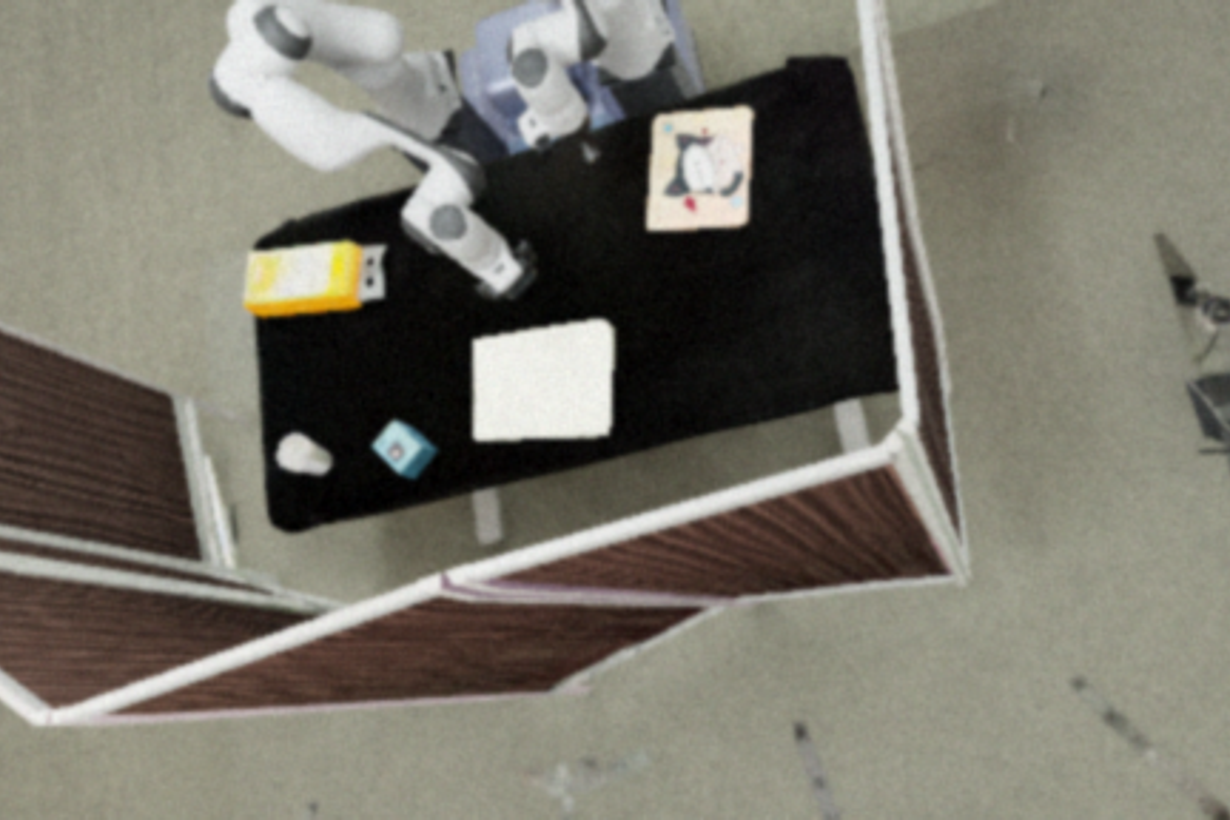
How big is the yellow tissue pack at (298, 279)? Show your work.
Actual size ≈ 31.5 cm
Opposite edges: (245, 284), (381, 272)
Apparent size = √((381 − 245)² + (284 − 272)²) = 137 px
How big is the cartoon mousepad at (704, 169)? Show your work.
Actual size ≈ 20.1 cm
Opposite edges: (652, 169), (748, 169)
Apparent size = 748 − 652 = 96 px
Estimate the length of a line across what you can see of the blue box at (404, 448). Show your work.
Actual size ≈ 11.3 cm
Opposite edges: (384, 428), (423, 467)
Apparent size = √((423 − 384)² + (467 − 428)²) = 55 px
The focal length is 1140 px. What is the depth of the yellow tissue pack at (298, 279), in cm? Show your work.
Distance from the camera = focal length × actual size / apparent size = 1140 × 31.5 / 137 = 262.1 cm
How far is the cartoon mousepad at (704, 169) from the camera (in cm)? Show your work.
Distance from the camera = focal length × actual size / apparent size = 1140 × 20.1 / 96 = 238.7 cm
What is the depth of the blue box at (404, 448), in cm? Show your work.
Distance from the camera = focal length × actual size / apparent size = 1140 × 11.3 / 55 = 234.2 cm
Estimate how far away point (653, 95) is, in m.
2.496
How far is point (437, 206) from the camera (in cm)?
203.7
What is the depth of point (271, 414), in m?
2.505
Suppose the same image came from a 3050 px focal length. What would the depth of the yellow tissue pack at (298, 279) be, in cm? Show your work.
Distance from the camera = focal length × actual size / apparent size = 3050 × 31.5 / 137 = 701.3 cm
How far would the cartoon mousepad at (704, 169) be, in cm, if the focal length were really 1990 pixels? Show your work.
Distance from the camera = focal length × actual size / apparent size = 1990 × 20.1 / 96 = 416.7 cm
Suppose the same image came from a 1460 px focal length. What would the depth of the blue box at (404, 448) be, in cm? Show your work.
Distance from the camera = focal length × actual size / apparent size = 1460 × 11.3 / 55 = 300.0 cm
